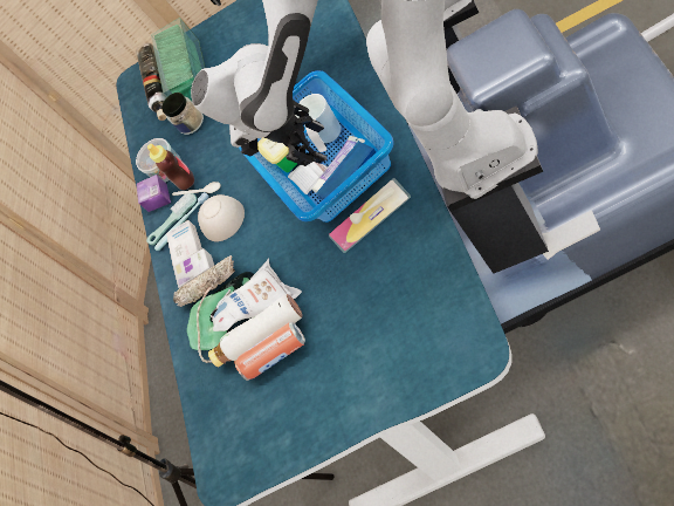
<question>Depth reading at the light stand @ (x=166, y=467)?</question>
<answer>2.41 m</answer>
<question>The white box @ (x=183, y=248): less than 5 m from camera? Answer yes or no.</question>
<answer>Yes</answer>
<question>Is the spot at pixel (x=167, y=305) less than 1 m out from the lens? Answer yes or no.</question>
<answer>No</answer>
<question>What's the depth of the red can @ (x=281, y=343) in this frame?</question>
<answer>2.02 m</answer>
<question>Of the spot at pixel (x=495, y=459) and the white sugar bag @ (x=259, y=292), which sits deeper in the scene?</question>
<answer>The spot at pixel (x=495, y=459)</answer>
